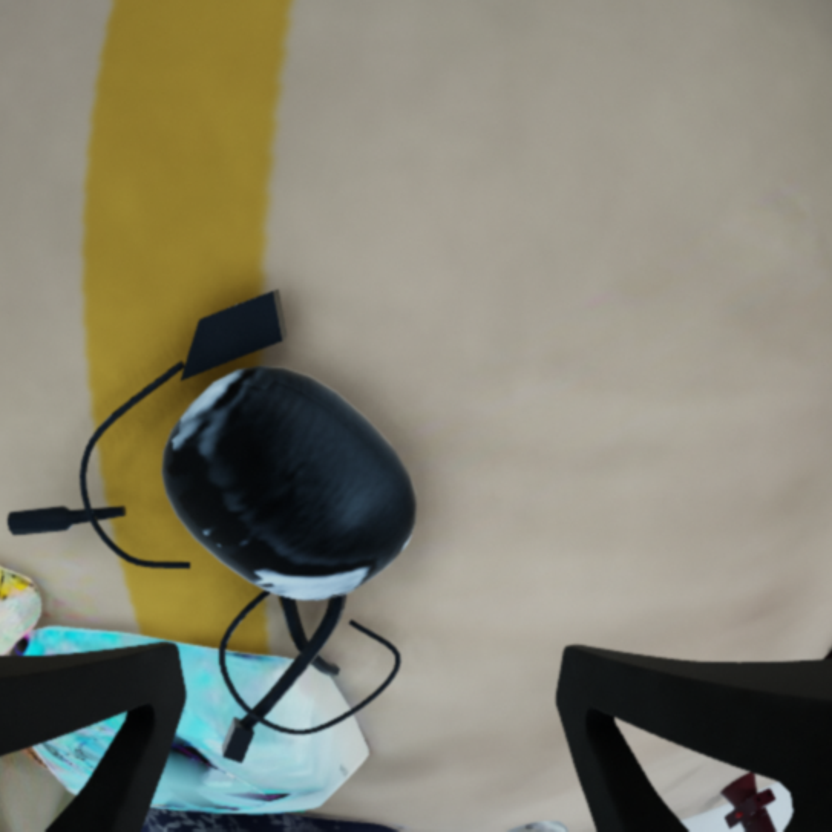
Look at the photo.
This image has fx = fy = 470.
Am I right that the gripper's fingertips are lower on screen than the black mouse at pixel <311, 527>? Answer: Yes.
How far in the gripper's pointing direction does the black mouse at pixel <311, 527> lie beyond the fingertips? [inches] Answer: 1.2 in.
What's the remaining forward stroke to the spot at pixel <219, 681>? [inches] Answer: 2.7 in.
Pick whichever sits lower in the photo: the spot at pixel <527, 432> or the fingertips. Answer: The fingertips.
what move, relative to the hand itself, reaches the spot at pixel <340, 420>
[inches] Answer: Left 0.3 in, then up 2.0 in, then forward 1.1 in.
